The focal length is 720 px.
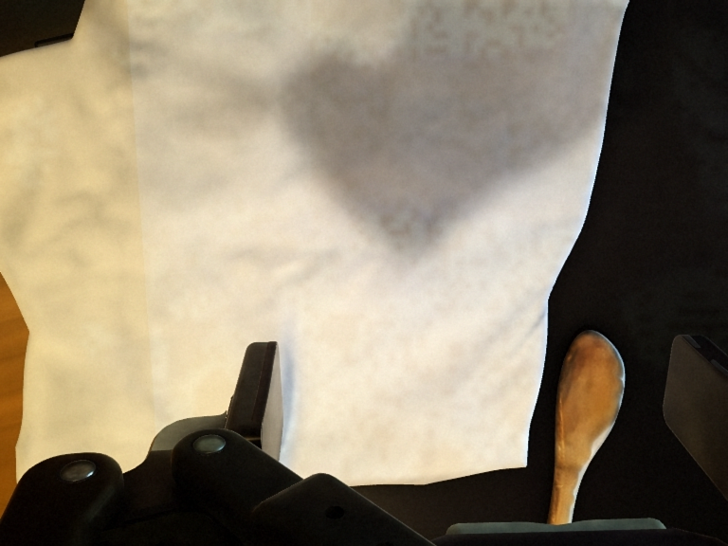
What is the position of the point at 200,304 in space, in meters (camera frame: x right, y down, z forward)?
(-0.081, 0.016, 0.356)

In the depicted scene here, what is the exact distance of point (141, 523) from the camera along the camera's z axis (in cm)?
10.5

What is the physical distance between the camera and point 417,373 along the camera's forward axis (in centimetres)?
38.9

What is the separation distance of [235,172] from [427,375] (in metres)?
0.149

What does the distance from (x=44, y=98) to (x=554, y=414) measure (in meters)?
0.319

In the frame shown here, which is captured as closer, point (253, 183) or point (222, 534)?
point (222, 534)

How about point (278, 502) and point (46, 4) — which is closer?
point (278, 502)

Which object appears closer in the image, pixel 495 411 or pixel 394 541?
pixel 394 541

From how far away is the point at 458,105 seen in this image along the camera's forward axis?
0.350m

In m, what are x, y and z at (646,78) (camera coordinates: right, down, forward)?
(0.146, -0.101, 0.374)

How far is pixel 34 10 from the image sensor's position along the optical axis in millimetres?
591

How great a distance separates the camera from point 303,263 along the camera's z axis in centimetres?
35.9

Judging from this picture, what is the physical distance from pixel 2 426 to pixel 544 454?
1008mm

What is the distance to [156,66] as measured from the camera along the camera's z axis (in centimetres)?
31.9

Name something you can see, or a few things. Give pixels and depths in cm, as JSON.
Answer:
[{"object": "wooden spoon", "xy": [578, 399], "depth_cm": 41.5}]

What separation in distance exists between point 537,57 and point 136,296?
0.744 ft

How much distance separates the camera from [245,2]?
1.040ft

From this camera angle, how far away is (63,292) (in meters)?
0.351
